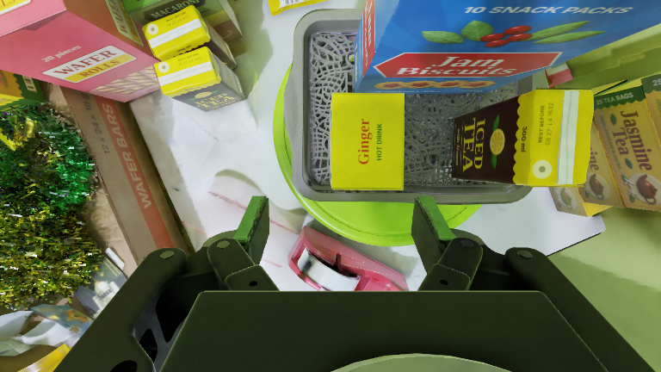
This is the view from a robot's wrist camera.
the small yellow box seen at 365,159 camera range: 21.7 cm
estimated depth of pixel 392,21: 15.2 cm
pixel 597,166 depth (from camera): 39.5 cm
